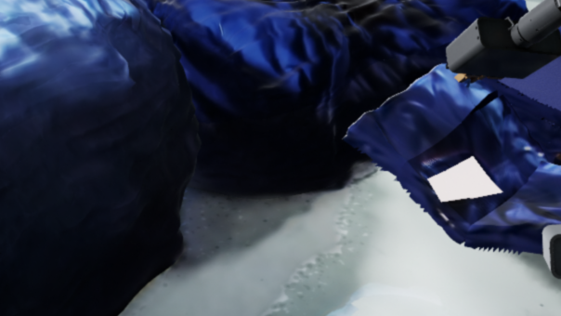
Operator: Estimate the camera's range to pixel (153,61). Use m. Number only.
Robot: 1.21
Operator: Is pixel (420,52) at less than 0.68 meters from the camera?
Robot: no
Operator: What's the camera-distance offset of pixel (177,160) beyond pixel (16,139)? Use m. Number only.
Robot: 0.24
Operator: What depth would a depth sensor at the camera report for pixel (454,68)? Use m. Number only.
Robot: 1.16
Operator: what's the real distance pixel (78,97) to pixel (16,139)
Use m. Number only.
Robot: 0.12
